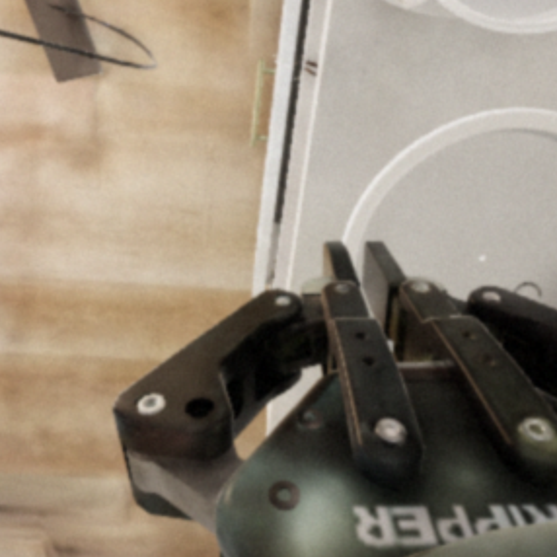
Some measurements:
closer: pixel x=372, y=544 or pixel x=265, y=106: Pixel x=372, y=544.
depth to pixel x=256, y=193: 37.0 in.
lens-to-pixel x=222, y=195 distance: 37.0 in.
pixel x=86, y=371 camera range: 45.9 in.
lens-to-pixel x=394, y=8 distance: 10.1 in.
